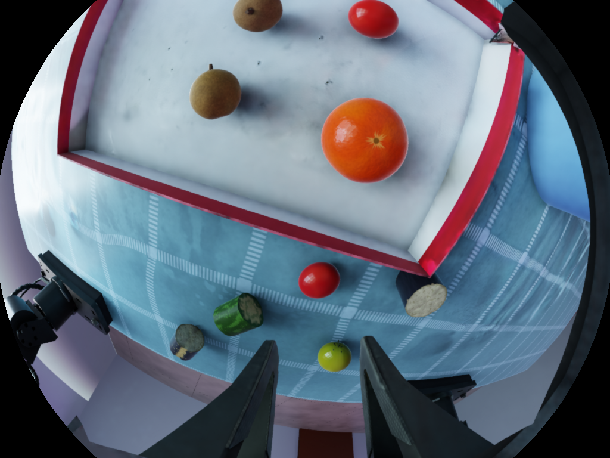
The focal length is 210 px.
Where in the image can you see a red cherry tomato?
(311, 281)

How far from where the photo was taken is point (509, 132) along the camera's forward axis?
0.238ft

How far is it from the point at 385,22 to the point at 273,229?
0.410ft

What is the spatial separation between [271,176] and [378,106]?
7.3 cm

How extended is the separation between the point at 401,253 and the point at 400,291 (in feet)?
0.100

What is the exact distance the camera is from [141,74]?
9.4 centimetres

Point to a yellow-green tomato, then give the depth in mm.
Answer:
[330, 362], 166 mm

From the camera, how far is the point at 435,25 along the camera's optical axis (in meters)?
0.075

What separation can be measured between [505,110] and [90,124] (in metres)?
0.316

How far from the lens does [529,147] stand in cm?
9.8

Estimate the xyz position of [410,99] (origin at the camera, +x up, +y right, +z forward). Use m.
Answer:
(0.078, 0.064, 0.101)

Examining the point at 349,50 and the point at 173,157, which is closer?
the point at 349,50

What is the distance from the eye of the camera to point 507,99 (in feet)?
0.228

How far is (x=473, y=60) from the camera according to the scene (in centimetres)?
8.1

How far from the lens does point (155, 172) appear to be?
0.120 m

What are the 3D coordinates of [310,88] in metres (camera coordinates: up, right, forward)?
(0.080, 0.003, 0.103)

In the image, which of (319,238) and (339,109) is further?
(319,238)

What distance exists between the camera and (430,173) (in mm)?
119

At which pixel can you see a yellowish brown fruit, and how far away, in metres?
(217, 84), 0.079 metres

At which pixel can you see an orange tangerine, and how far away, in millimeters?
(372, 131), 79 millimeters
